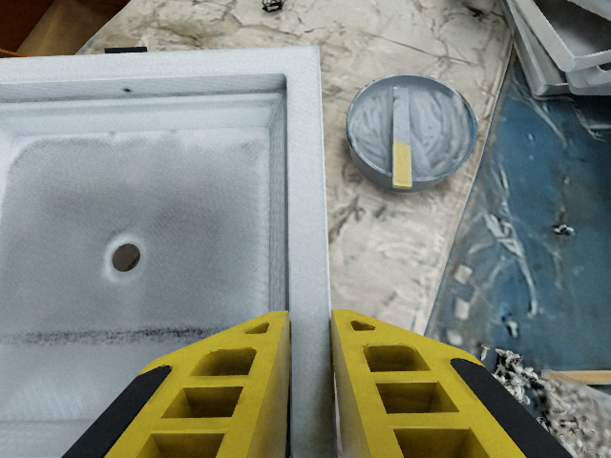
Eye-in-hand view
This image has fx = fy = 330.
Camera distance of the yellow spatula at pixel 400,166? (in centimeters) approx. 14.7 centimeters
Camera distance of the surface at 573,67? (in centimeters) approx. 15.6 centimeters
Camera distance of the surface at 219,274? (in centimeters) approx. 12.0 centimeters
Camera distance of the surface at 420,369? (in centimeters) approx. 6.6 centimeters
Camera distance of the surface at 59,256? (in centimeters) approx. 12.3 centimeters
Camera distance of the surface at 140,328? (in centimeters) approx. 11.5 centimeters
